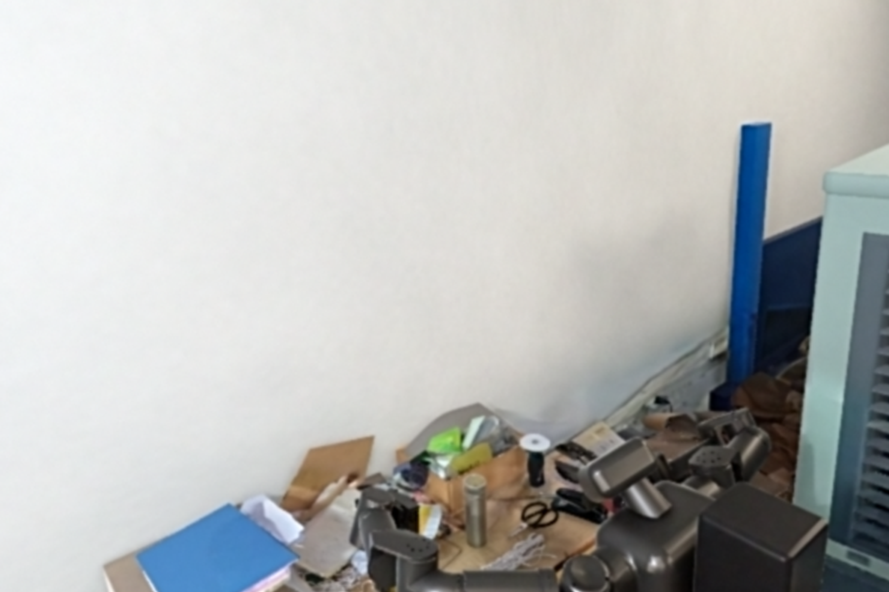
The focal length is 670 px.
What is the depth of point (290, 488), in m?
1.853
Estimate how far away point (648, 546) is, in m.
1.232
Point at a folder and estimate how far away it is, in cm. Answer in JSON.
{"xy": [234, 570], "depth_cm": 149.8}
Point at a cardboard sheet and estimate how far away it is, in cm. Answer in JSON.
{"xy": [329, 476], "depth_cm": 193.7}
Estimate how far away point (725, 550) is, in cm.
113.1
